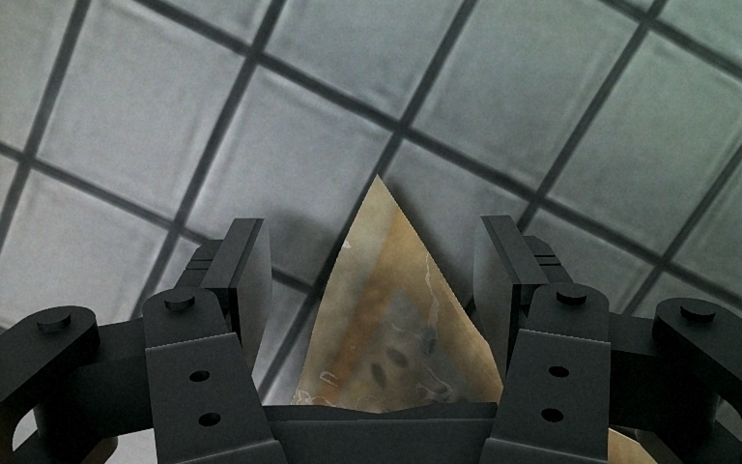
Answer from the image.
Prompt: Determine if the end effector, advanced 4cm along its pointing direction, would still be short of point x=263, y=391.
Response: No.

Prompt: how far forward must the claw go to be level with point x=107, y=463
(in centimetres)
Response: About 1.7cm.

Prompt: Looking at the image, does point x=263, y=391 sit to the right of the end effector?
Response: No.

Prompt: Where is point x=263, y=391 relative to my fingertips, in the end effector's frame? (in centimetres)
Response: Left: 3.0cm; down: 4.7cm; forward: 1.8cm.

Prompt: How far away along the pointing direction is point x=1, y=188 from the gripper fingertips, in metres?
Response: About 0.020m.

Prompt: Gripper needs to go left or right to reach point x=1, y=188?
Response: Left.

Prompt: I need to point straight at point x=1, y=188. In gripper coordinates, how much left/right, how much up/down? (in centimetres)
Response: Left: 9.0cm; up: 1.1cm.

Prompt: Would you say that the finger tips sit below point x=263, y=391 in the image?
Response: No.

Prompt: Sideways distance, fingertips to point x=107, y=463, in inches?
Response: Left: 3.0in.

